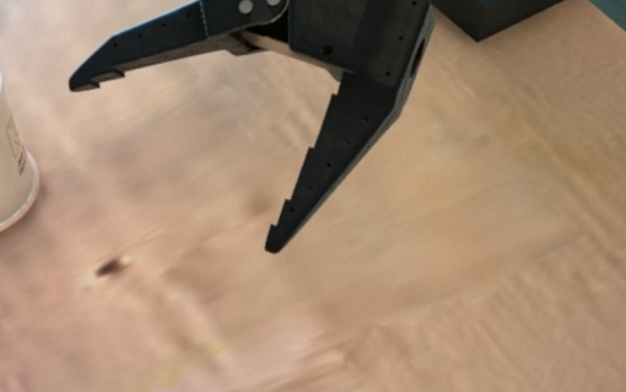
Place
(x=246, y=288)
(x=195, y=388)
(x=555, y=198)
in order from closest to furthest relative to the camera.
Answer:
1. (x=195, y=388)
2. (x=246, y=288)
3. (x=555, y=198)

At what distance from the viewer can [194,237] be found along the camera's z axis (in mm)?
471

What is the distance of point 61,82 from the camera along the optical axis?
52.5 cm

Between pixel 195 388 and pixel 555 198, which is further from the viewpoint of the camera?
pixel 555 198

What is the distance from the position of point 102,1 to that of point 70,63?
4.7 cm

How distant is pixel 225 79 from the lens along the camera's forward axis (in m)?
0.535

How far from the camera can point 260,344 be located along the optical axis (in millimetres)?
439

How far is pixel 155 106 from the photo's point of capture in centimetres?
52.0

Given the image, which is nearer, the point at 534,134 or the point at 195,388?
the point at 195,388

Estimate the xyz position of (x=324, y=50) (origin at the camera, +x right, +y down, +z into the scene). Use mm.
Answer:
(4, -49, 378)

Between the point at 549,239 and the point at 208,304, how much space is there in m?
0.151

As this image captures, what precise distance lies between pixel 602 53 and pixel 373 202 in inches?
6.26

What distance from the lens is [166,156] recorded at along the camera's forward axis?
1.640 feet

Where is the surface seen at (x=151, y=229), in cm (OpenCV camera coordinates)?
(-6.9, 1.4, 47.2)

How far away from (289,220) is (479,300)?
112mm

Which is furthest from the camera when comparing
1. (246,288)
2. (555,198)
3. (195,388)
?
(555,198)

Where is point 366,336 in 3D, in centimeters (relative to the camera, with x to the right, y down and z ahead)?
(2.1, 5.6, 44.6)

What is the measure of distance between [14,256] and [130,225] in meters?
0.050

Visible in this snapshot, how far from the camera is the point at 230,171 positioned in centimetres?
49.7

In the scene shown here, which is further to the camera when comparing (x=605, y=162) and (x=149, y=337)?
(x=605, y=162)

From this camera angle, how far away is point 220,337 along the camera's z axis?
0.440 metres

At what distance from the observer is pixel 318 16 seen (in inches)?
14.70

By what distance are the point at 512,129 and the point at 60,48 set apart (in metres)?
0.221
